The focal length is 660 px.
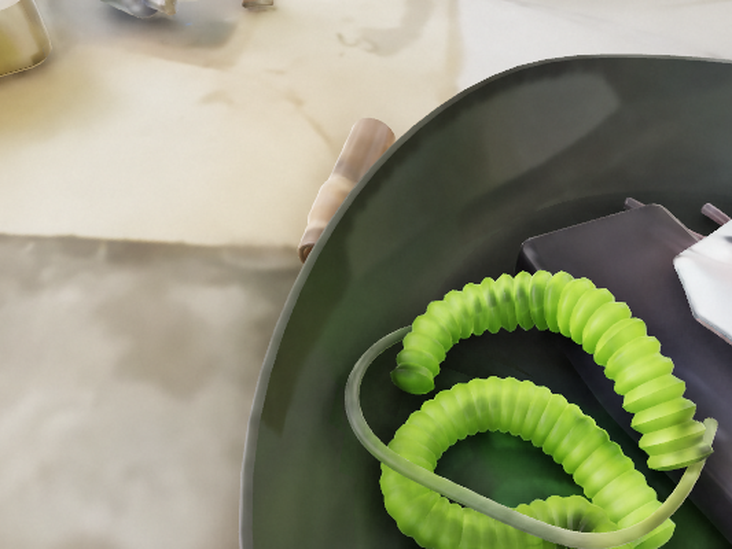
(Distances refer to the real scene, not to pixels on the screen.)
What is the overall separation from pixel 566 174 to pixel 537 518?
104 mm

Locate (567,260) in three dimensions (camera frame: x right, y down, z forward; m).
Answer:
(0.050, -0.004, 0.162)

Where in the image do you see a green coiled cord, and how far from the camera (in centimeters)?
(626,514), 12.6 centimeters

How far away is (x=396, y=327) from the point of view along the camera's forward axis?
0.17 m

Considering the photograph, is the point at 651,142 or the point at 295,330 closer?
the point at 295,330

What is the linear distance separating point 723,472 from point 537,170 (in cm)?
9.6

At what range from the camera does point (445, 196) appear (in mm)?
180

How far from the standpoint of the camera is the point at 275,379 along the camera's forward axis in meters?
0.13

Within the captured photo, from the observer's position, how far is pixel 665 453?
12.7 cm

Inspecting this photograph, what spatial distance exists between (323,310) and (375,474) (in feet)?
0.12

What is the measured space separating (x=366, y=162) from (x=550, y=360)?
0.07m

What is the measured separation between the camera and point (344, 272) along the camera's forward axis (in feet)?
0.51

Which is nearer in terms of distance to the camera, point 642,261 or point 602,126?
point 642,261

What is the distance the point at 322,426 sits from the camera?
0.14 m

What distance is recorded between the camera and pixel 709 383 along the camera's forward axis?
0.461 feet

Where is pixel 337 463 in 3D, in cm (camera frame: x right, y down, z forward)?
(-0.6, 4.1, 14.3)

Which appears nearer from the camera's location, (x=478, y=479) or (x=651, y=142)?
(x=478, y=479)

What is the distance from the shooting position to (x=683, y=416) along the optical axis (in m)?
0.13
